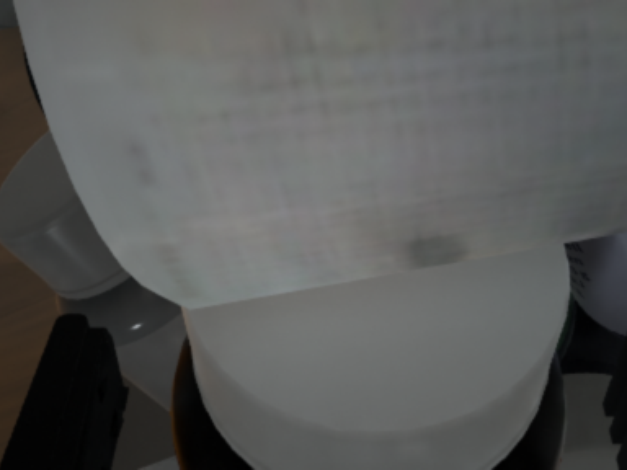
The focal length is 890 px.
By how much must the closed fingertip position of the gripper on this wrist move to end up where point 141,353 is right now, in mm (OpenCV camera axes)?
(-43, 9, 77)

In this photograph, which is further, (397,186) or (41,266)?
(41,266)

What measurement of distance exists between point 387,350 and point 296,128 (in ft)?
0.132

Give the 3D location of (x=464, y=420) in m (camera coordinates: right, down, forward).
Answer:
(0.016, 0.020, 0.093)

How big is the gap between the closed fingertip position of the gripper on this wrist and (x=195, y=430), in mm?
29

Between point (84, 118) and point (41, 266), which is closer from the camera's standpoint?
point (84, 118)

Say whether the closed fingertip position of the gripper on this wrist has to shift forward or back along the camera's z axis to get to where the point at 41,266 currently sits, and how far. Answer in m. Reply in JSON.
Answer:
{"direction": "forward", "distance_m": 0.070}

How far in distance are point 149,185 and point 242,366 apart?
0.036 m

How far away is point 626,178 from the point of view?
0.222 feet

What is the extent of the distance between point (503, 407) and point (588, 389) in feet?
0.381

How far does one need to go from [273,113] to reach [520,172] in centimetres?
1.9

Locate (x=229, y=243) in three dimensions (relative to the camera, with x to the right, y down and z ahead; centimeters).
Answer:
(-0.7, 0.1, 7.1)

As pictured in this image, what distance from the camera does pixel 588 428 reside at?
0.196 m

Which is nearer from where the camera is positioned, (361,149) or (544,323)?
(361,149)

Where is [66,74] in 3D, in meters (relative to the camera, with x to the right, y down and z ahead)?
(-0.017, -0.011, 0.062)

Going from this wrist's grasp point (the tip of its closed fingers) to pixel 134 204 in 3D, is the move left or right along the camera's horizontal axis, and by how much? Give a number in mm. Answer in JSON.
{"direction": "left", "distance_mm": 21}

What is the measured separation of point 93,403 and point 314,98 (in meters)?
0.052

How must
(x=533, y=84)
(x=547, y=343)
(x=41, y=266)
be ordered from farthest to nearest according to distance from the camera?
1. (x=41, y=266)
2. (x=547, y=343)
3. (x=533, y=84)

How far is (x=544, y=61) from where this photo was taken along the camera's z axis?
2.37 inches

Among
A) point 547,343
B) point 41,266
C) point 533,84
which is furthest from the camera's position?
point 41,266

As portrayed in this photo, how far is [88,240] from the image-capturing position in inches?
6.77

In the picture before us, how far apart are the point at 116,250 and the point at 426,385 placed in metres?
0.038

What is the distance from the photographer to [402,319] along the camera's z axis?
99 mm

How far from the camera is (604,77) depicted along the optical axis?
61 mm

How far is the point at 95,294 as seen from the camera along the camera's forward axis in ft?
0.593

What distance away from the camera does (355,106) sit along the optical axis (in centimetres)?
6.2

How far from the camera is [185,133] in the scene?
63 millimetres
